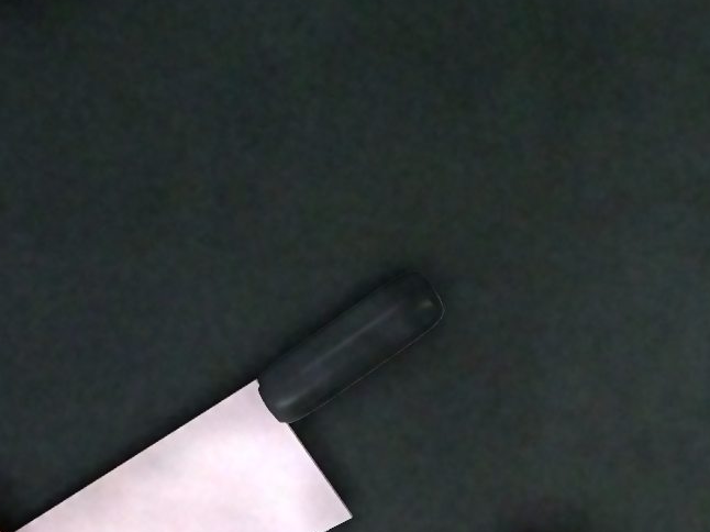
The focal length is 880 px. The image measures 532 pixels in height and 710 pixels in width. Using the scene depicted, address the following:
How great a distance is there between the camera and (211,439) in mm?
271

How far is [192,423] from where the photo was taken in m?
0.271

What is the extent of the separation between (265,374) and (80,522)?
77mm

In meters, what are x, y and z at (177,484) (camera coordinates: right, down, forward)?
(-0.056, 0.068, 0.273)

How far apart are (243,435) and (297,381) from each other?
2.5 centimetres

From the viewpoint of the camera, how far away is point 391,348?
0.264 m

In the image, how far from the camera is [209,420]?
270mm

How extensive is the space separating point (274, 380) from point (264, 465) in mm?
28

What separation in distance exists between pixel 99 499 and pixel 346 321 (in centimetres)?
9.7

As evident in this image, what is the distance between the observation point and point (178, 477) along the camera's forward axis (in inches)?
10.75

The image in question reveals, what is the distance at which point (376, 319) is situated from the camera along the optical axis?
0.263 m

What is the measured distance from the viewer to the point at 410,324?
263mm

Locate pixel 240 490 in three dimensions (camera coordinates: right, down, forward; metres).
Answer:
(-0.036, 0.070, 0.273)

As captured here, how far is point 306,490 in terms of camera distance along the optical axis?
0.272 meters

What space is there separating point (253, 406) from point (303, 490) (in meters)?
0.031

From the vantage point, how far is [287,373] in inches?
10.44

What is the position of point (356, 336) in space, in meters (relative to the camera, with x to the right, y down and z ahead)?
(0.000, 0.021, 0.263)
